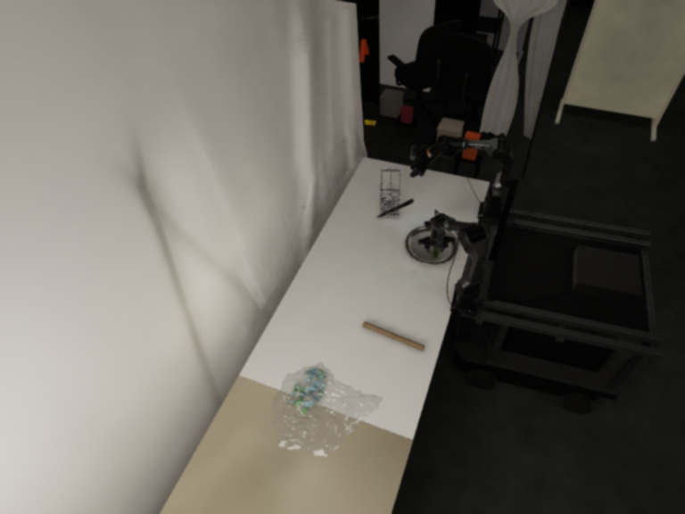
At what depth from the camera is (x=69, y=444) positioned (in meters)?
1.31

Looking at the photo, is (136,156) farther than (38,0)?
Yes

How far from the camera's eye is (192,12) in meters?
1.31

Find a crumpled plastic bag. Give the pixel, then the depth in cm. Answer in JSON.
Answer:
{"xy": [300, 424], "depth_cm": 175.8}

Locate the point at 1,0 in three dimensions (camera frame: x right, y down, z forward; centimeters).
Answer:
(-63.2, -47.5, 85.9)

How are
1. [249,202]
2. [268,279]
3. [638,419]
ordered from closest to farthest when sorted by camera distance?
[249,202] → [268,279] → [638,419]

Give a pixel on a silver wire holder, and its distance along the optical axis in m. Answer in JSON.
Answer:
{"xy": [392, 203], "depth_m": 2.520}

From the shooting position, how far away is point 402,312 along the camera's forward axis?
81.72 inches

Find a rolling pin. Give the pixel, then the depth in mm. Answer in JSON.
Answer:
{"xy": [373, 327], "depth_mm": 2009}

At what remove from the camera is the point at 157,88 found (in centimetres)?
126.9

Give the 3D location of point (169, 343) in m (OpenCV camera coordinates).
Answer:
(-0.603, 0.301, 1.622)

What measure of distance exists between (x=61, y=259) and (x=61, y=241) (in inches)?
1.78

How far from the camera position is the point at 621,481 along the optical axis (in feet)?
7.41

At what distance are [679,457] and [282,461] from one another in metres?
2.00

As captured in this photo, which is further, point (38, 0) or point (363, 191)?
point (363, 191)

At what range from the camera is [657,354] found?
1866 mm

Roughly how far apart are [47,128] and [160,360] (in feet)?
2.86

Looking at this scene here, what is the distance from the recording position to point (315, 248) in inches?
92.72

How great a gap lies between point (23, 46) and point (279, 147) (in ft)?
3.70

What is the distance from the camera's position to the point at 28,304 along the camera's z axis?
107.3 centimetres
